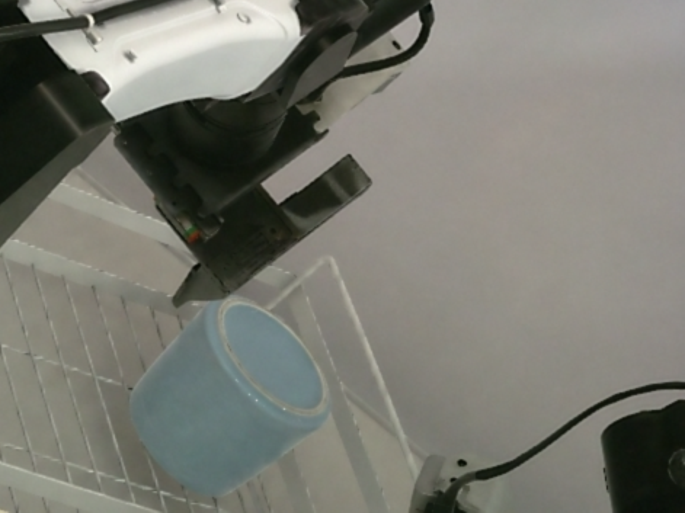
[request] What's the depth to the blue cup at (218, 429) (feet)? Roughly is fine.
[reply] 6ft
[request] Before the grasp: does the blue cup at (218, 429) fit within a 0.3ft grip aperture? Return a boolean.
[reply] false
